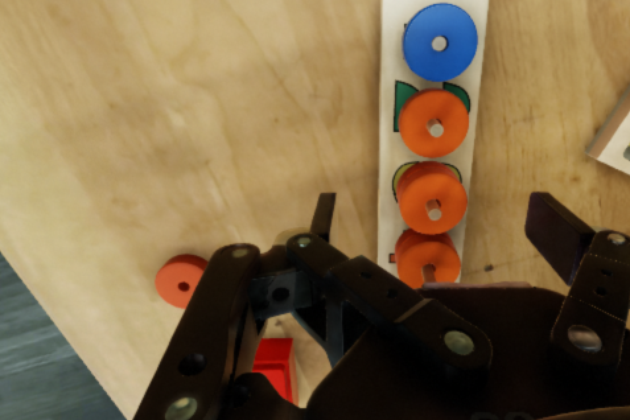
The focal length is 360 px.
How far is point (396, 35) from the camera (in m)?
0.183
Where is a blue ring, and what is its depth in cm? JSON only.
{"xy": [416, 60], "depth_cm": 17.8}
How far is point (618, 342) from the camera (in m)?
0.070
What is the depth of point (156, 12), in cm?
18.8
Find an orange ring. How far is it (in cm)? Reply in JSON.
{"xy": [453, 128], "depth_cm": 19.0}
